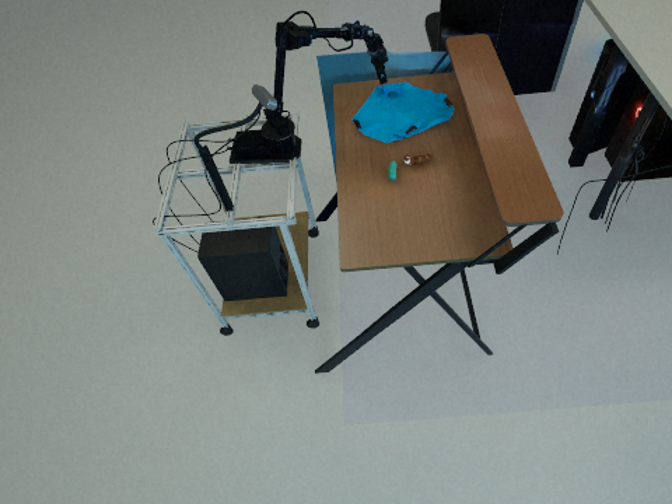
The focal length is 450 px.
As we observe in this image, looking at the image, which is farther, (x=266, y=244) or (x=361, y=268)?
(x=266, y=244)

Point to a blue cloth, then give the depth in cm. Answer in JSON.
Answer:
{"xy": [419, 102], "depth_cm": 152.8}

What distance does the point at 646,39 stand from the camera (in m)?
1.610

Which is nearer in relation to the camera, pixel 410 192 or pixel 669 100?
pixel 410 192

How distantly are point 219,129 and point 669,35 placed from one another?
5.466 ft

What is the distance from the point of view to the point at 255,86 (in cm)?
109.4

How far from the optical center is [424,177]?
132.5 cm

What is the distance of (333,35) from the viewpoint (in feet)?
4.309

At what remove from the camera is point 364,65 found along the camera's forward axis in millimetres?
1662

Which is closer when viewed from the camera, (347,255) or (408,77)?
(347,255)

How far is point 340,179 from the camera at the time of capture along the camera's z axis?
1.357 metres

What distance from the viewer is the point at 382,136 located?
144.3 cm

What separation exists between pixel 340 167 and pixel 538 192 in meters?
0.583

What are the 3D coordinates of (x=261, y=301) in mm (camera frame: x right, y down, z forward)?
(-293, 193, 1784)

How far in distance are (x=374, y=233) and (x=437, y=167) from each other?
0.309 meters

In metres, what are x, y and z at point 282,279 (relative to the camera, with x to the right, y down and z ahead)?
(-0.202, 0.101, 1.709)

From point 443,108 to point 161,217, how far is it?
0.961 m

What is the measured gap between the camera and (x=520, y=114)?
49.06 inches
